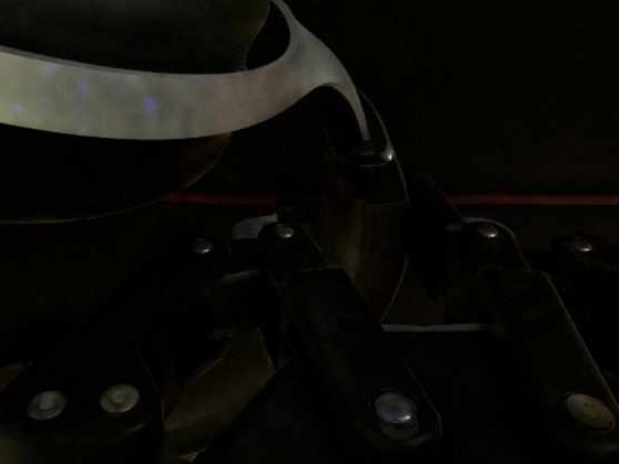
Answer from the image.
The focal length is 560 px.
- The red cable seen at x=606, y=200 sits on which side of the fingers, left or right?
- It's right for the red cable seen at x=606, y=200.
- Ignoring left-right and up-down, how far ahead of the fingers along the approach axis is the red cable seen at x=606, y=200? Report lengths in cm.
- 3.3 centimetres or so.
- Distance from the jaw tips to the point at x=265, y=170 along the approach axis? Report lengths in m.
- Looks like 0.036 metres.
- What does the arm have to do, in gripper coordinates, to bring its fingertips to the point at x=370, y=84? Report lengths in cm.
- Go 1.0 centimetres right, 2.9 centimetres up and 2.7 centimetres forward.
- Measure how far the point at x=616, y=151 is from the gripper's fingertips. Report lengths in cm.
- Estimated at 10.9 centimetres.
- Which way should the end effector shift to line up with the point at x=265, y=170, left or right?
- Left, judging by the image.
